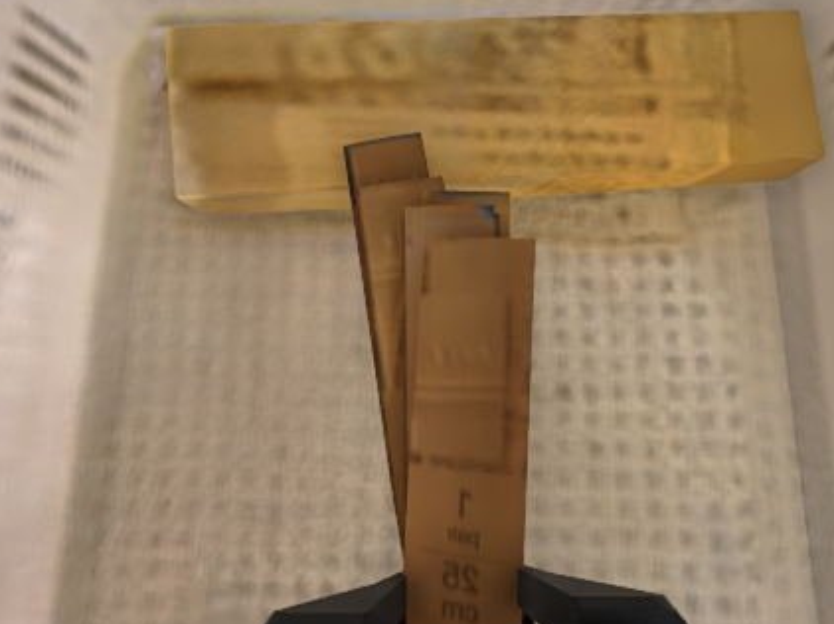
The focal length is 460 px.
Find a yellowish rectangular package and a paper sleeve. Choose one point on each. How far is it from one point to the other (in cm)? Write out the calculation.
Yellowish rectangular package: at (364, 81), depth ≈ 19.3 cm
Paper sleeve: at (461, 591), depth ≈ 13.4 cm
Gap in the image plane ≈ 18.0 cm
Depth gap = 19.3 - 13.4 = 5.9 cm
Straight-line distance = sqrt(gap in the image plane^2 + depth gap^2) = sqrt(18.0^2 + 5.9^2) = 18.9 cm
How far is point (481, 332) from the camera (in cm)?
14.2
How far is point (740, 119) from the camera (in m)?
0.188
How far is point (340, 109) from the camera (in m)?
0.191
